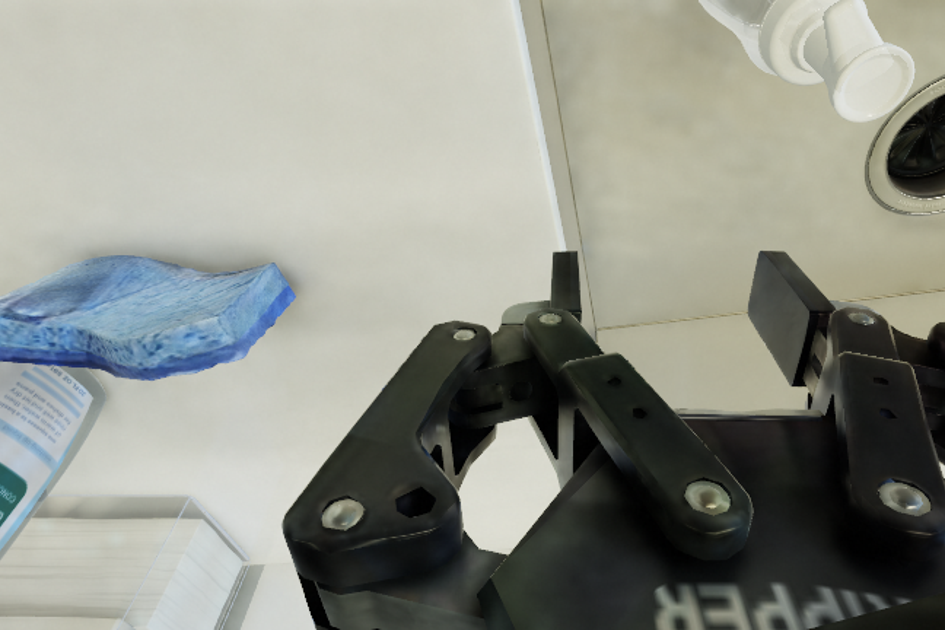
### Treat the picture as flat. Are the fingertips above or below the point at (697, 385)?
In the picture, the fingertips are above the point at (697, 385).

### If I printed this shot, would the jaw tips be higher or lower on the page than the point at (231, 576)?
The jaw tips are higher in the shot.

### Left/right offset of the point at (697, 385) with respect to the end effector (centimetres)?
Lining my fingers up with the point at (697, 385) takes a sideways move of 9.0 cm right.

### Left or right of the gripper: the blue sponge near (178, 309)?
Relative to the gripper, the blue sponge near (178, 309) is on the left.

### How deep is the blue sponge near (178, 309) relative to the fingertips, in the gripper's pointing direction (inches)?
Along the gripper's pointing direction, the blue sponge near (178, 309) lies ahead of the fingertips by 2.1 in.

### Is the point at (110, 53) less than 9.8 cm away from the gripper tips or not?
no

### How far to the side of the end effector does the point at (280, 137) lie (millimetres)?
The arm's lateral step to align the jaws with the point at (280, 137) is 145 mm left.

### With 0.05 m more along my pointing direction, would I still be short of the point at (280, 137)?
yes

